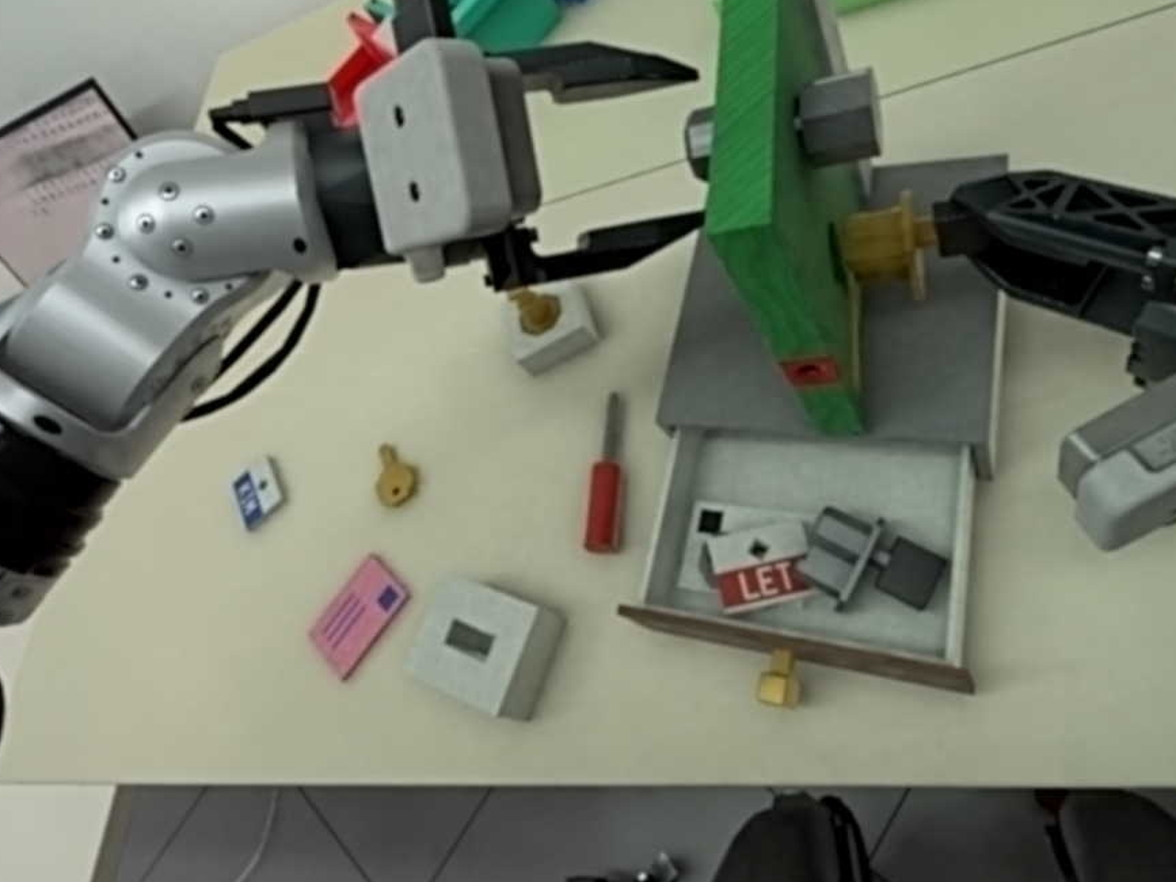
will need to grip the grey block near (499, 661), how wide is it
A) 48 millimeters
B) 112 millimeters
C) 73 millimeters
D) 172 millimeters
C
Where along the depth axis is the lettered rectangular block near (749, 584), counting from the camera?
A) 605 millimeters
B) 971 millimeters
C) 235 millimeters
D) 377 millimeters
D
